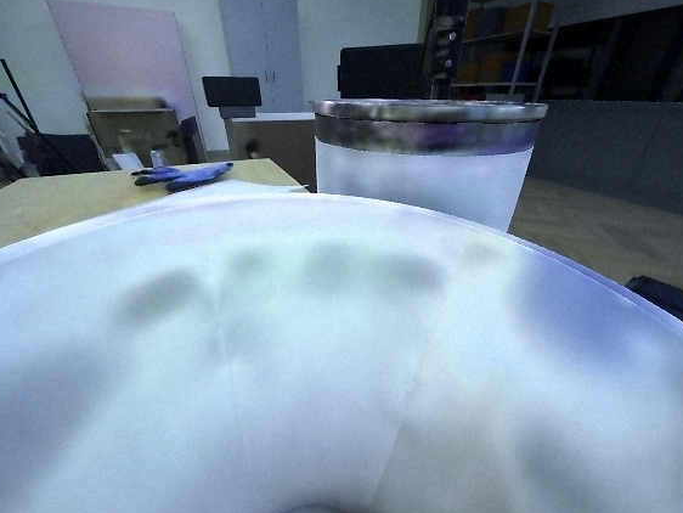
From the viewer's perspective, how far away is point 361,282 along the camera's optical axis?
0.265 feet

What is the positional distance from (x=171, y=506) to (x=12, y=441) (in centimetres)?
4.9

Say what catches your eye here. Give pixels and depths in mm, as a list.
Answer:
- glove (170, 178): 544 mm

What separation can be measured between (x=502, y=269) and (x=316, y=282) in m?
0.05

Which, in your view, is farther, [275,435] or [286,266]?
[275,435]

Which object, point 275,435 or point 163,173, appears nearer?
point 275,435

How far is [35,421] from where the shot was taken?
39 mm

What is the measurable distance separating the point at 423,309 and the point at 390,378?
28 mm

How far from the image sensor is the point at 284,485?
0.11m

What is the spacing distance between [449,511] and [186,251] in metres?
0.09

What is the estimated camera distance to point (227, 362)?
77mm

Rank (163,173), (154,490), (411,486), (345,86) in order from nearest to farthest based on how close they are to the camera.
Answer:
(154,490) < (411,486) < (163,173) < (345,86)

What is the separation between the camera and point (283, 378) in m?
0.09

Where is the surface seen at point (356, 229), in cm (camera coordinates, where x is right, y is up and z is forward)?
(0.4, 0.7, 7.5)

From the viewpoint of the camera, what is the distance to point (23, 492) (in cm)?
3.7

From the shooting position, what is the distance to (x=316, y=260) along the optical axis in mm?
78

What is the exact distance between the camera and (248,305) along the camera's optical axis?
2.97 inches

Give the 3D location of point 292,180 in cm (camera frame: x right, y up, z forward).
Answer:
(-10.2, 16.1, 59.4)
